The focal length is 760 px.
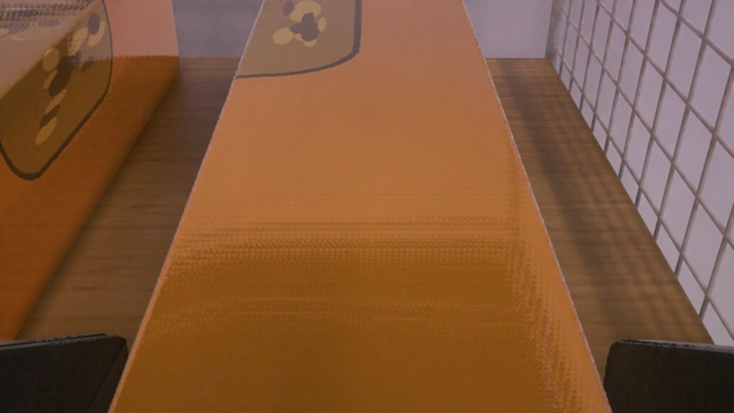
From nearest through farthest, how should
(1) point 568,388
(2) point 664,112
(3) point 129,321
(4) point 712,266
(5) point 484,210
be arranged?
(1) point 568,388 < (5) point 484,210 < (3) point 129,321 < (2) point 664,112 < (4) point 712,266

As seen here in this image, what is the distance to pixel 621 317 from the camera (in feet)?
0.439

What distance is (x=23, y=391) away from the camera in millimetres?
68

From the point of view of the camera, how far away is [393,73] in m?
0.114

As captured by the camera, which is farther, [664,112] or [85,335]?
[664,112]

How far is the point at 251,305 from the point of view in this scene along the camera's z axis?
0.223 ft

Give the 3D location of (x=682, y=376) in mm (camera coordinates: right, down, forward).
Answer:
(30, 16, 73)

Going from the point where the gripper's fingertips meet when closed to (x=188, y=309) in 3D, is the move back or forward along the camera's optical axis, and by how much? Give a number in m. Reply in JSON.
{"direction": "back", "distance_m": 0.023}

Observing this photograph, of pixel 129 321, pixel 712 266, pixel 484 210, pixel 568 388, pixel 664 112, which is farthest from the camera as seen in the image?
pixel 712 266

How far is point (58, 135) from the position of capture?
0.143m

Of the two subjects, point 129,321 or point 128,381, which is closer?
point 128,381

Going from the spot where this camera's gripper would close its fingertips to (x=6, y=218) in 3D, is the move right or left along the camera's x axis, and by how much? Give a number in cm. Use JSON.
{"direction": "left", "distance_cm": 5.8}

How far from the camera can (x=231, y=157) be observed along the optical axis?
0.092 metres

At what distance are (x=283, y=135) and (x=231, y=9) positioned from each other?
0.234m

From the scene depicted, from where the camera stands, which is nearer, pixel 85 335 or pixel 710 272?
pixel 85 335

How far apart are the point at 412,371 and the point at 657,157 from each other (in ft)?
1.045

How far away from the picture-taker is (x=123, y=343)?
94 millimetres

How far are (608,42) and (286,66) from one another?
107mm

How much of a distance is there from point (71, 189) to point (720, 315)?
0.123 meters

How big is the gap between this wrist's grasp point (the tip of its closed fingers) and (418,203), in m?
0.017

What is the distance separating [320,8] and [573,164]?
0.248 feet

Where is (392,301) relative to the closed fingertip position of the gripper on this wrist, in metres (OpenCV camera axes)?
(0.003, -0.006, -0.021)

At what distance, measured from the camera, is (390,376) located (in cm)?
6.1

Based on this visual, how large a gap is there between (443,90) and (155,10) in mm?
123

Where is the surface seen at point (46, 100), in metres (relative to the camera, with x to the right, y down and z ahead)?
(-0.058, -0.019, 0.138)

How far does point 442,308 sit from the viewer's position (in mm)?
68

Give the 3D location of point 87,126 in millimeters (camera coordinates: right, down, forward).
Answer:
(-58, -16, 156)
